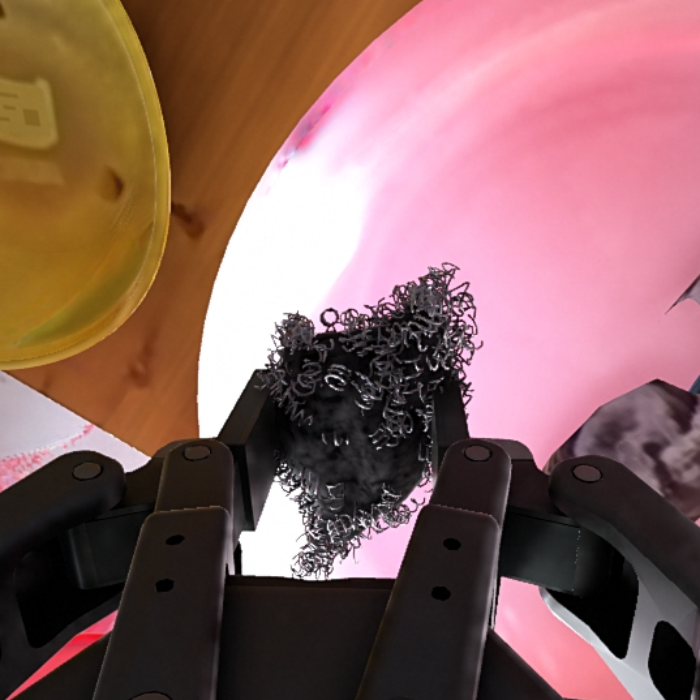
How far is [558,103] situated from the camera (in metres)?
0.252

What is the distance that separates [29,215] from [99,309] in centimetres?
7.0

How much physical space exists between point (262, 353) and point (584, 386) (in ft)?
0.548

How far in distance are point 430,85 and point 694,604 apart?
0.139m

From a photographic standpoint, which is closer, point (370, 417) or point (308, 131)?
point (370, 417)

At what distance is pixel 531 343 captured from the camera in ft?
0.974

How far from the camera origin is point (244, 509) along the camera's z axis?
0.133 metres

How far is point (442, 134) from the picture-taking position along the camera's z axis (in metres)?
0.224

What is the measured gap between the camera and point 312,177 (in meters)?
0.184

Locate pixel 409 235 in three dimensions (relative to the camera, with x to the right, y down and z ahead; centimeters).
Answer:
(2.7, -5.2, 28.4)

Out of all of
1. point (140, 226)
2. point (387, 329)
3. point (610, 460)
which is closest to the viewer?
point (610, 460)

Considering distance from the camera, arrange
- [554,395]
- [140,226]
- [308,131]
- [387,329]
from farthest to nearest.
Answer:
1. [554,395]
2. [140,226]
3. [308,131]
4. [387,329]

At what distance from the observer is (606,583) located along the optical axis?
0.366ft

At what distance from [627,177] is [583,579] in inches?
8.06

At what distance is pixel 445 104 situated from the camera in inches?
7.60

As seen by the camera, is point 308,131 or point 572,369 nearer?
point 308,131

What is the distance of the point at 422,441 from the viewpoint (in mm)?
151

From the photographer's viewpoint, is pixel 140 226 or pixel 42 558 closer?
pixel 42 558

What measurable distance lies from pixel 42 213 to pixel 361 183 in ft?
0.589

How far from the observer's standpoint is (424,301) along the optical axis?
0.445 ft

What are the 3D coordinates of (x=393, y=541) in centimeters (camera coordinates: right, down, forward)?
(2.1, 9.0, 30.4)

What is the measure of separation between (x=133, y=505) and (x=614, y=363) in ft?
0.795

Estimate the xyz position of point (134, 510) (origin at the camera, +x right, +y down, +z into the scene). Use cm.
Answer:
(-3.7, 2.8, 11.5)
